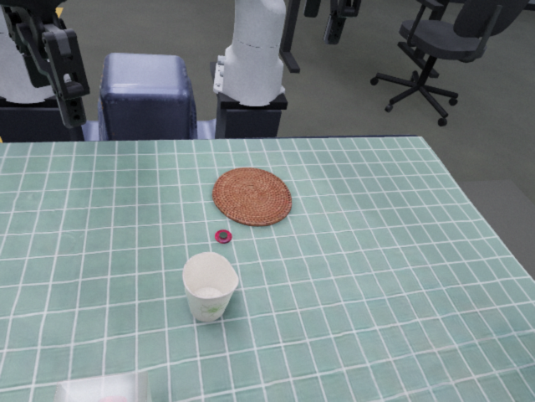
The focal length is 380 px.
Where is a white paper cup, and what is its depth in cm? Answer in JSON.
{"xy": [206, 295], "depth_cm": 56.6}
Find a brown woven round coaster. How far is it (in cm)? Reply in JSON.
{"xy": [238, 193], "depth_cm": 72.8}
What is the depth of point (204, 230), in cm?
66.0
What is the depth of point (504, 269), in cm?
70.6
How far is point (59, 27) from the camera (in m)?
0.345
